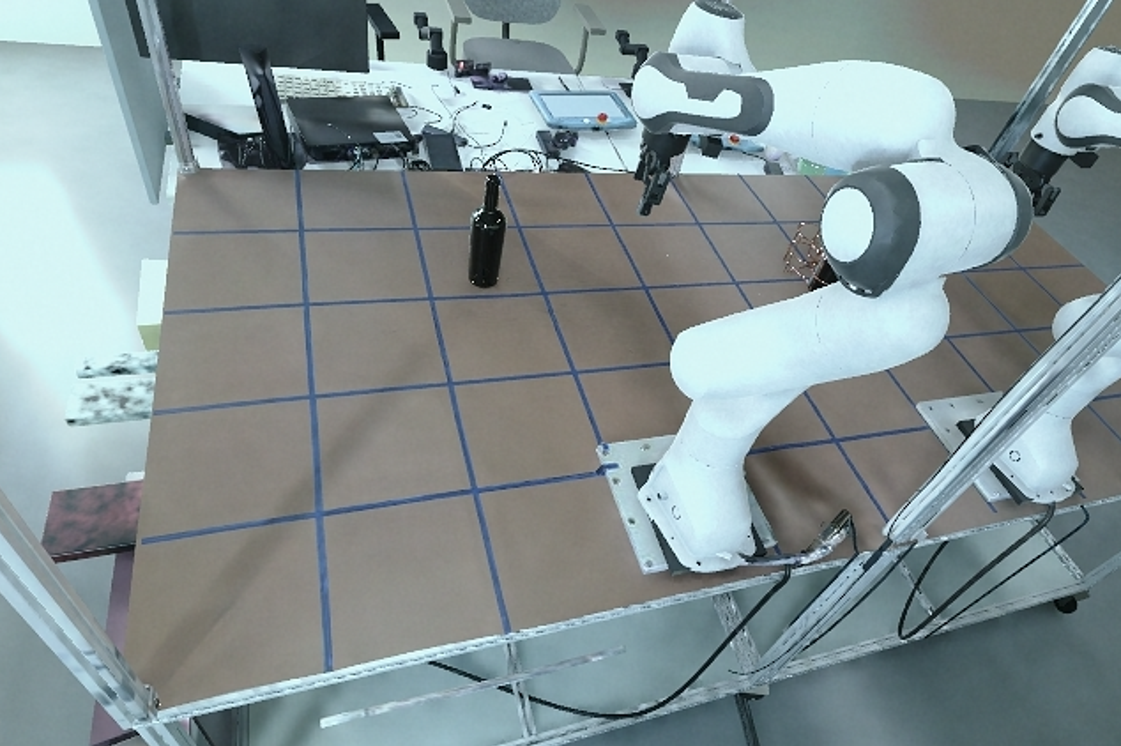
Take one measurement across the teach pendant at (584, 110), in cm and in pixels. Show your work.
Real size ≈ 31.4 cm
Edge pixels: (537, 110), (629, 110)
Size in pixels = 629 - 537 = 92 px
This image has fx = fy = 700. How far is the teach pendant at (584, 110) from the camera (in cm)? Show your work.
Depth = focal length × real size / size in pixels = 700 × 31.4 / 92 = 238.9 cm
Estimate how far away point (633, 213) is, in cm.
181.5
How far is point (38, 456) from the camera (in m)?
1.91
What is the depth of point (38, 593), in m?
0.59
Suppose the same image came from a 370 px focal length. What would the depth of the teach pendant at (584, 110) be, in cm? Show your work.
Depth = focal length × real size / size in pixels = 370 × 31.4 / 92 = 126.3 cm
